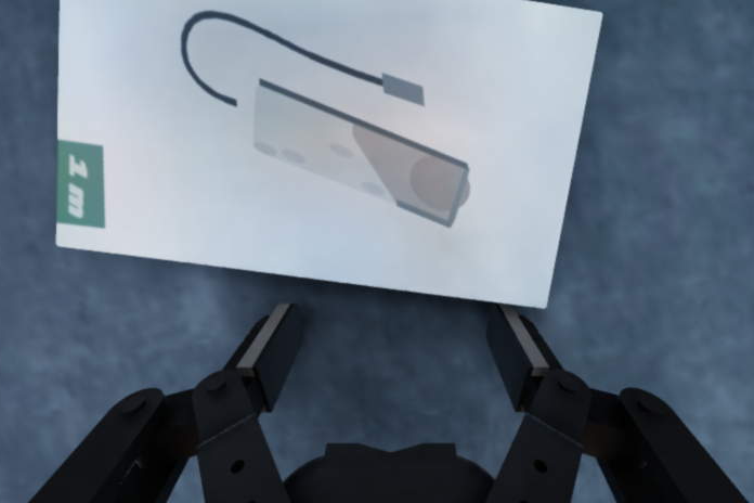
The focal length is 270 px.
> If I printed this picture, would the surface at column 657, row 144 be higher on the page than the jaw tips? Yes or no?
yes
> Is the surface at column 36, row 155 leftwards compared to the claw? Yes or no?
yes
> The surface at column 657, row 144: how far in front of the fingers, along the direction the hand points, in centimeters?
around 3.2 centimeters
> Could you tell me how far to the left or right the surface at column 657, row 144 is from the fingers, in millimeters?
right 121 millimeters
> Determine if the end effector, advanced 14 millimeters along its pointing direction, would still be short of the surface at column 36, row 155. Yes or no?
yes
